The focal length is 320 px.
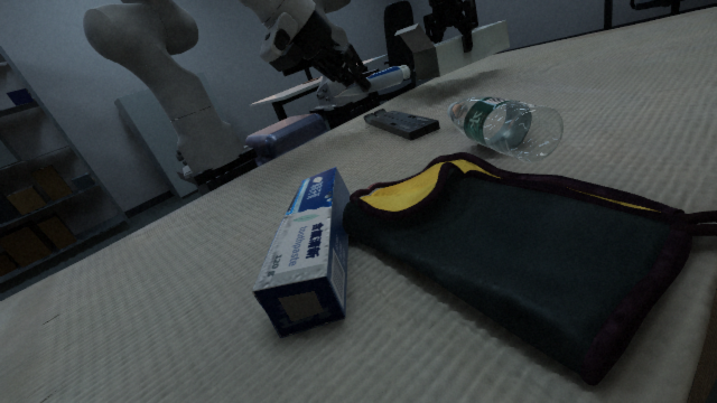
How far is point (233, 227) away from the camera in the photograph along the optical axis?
1.537 ft

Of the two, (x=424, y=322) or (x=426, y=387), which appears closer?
(x=426, y=387)

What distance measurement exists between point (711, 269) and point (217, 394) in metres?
0.315

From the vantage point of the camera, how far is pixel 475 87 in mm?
773

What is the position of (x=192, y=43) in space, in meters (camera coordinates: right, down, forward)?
(-0.418, -0.399, 0.794)

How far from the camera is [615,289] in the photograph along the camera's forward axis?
0.164 meters

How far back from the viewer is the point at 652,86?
0.440 meters

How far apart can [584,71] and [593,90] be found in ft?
0.485

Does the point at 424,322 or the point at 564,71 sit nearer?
the point at 424,322

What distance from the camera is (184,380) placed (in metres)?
0.236

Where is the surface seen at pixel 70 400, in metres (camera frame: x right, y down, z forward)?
(-0.234, 0.161, 0.256)

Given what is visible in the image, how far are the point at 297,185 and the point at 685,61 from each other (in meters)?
0.642

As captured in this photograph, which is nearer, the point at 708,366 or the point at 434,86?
the point at 708,366

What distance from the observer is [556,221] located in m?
0.217

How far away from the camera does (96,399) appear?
24.7cm

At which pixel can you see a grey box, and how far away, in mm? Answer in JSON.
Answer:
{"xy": [439, 56], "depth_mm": 708}

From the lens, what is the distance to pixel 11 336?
385mm

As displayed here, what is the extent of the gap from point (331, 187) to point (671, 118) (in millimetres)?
385

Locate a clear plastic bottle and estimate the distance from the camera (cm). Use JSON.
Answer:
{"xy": [517, 132], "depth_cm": 33.1}

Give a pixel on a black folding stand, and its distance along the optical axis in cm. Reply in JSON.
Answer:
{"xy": [399, 128], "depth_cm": 59.9}
